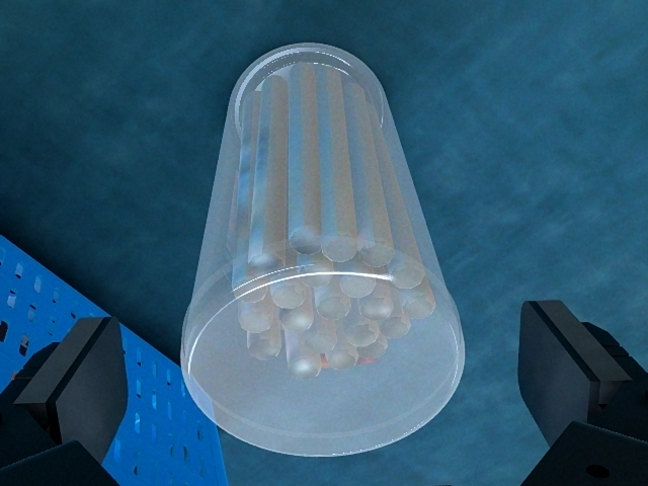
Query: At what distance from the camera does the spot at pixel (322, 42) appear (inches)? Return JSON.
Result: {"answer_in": 8.4}
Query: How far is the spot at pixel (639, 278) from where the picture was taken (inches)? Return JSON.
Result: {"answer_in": 10.8}
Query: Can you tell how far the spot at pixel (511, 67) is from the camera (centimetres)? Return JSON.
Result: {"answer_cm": 21.9}
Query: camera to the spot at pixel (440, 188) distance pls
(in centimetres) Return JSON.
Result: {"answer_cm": 24.6}
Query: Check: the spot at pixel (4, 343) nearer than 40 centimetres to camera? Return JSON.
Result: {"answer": true}
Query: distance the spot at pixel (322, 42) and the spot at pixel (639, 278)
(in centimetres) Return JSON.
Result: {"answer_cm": 15.5}
